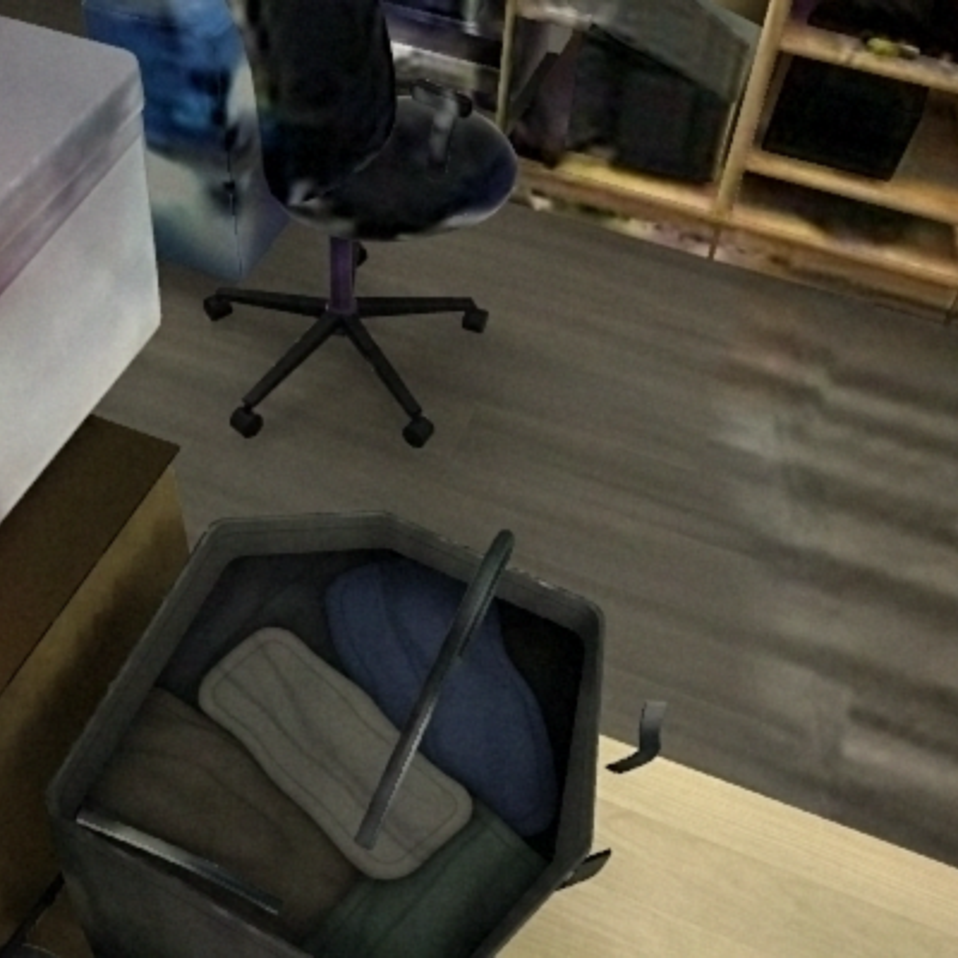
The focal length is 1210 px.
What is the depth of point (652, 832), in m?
1.172
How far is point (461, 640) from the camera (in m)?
0.867
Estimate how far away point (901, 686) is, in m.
2.297
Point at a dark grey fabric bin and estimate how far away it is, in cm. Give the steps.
Position in the image: (456, 755)
Edge pixels: (79, 734), (598, 734)
Size in the image = 598 − 79 = 519 px
Physical size ≈ 39.4 cm
Depth = focal length × physical size ÷ size in the image = 1210 × 39.4 ÷ 519 = 91.9 cm
